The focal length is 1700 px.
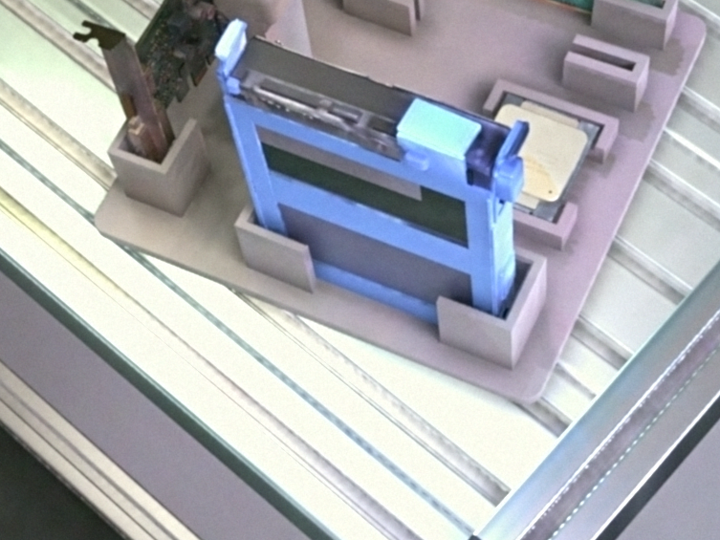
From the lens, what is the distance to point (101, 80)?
2.730ft

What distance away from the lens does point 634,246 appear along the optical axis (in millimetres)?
752

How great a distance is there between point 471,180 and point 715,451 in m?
0.87

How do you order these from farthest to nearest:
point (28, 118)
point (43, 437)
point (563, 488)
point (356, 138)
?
point (43, 437)
point (28, 118)
point (563, 488)
point (356, 138)

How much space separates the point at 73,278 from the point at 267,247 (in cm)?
10.3

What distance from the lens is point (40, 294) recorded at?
785 mm

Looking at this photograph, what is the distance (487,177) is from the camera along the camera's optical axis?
1.968 ft

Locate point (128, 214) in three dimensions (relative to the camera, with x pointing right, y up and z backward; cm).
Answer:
(-10.5, 2.5, -77.3)

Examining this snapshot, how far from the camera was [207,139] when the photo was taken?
78.8 centimetres

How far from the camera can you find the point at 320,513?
2.326ft

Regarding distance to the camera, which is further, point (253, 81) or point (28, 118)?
point (28, 118)

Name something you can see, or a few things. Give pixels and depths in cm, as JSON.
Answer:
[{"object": "hard drive", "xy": [334, 153], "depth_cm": 63.4}]

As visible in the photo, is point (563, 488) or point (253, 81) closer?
point (253, 81)

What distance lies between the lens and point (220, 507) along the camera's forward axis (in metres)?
1.44

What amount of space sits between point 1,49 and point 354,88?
0.921 feet

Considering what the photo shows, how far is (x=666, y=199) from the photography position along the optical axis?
76.1 cm

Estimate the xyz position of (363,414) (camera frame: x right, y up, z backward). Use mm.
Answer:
(2, -62, -727)

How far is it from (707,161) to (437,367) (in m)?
0.16
